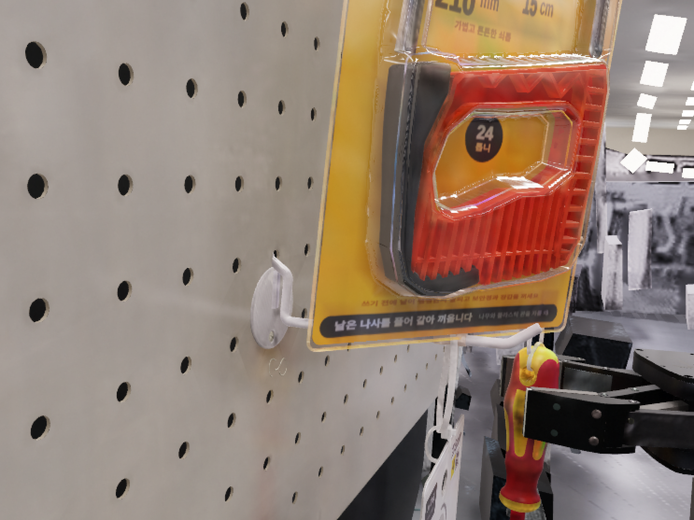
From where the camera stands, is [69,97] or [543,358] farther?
[543,358]

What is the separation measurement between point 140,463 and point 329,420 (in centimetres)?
14.9

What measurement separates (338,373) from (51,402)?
19.2cm

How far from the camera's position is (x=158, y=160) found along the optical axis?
19.0 centimetres

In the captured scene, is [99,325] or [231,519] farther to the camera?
[231,519]

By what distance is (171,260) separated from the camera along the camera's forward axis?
200mm

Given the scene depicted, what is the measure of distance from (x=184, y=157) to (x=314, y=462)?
18.2cm

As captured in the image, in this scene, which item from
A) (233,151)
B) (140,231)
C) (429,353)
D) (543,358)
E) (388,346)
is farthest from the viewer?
(429,353)

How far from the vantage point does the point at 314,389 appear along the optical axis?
313mm

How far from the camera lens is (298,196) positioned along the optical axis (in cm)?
27.5

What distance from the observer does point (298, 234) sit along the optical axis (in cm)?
27.9

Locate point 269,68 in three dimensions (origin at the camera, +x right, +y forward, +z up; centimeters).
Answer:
(-2.8, 24.2, 7.0)

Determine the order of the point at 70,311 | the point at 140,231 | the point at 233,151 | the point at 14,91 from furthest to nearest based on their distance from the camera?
1. the point at 233,151
2. the point at 140,231
3. the point at 70,311
4. the point at 14,91

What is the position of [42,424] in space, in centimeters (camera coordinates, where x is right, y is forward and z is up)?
(-11.7, 25.4, -6.3)

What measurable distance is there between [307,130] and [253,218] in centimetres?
5.5

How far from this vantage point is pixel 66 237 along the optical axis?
0.161 meters

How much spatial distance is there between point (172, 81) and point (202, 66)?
0.016 meters

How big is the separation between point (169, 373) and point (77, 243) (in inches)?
2.29

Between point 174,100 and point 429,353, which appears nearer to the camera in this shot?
point 174,100

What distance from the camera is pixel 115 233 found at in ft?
0.579

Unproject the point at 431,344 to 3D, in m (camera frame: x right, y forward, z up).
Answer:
(0.068, 0.527, -0.067)

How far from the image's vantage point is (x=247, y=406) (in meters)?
0.254

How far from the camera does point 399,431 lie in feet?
1.521
